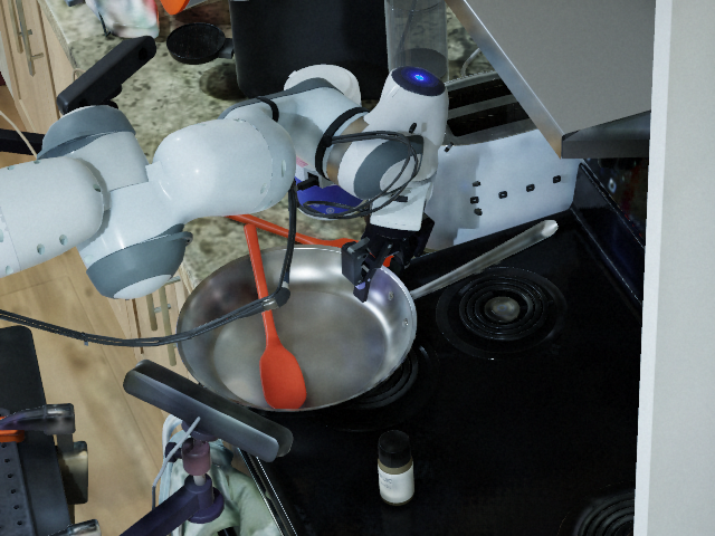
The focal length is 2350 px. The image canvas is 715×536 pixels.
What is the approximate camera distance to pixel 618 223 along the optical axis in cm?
311.2

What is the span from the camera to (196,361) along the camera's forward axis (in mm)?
3037

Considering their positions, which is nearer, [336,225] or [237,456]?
[237,456]

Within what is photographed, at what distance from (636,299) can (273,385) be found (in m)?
0.498

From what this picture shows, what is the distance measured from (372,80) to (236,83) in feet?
0.736

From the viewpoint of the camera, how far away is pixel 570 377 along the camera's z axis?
3017 mm

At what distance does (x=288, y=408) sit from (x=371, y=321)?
194mm

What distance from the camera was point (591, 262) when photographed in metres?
3.176

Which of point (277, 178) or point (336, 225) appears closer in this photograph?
point (277, 178)

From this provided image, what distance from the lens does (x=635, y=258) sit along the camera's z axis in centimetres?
308.5

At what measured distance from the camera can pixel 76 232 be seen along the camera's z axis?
2481 mm

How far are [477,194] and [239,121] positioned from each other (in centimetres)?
63.9

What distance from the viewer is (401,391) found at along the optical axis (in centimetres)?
300.1

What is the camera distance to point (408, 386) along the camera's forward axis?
3.007m

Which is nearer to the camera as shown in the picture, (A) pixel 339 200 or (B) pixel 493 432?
(B) pixel 493 432

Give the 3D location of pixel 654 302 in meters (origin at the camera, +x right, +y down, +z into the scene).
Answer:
(0.229, 0.026, 1.812)

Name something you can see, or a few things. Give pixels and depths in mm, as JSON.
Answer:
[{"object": "stove coil", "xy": [501, 334], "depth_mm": 3071}, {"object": "spice jar", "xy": [400, 477], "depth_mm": 2836}, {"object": "red spatula", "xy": [276, 359], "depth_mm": 3020}]

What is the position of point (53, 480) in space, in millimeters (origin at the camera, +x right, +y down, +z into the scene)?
(-360, 252, 2773)
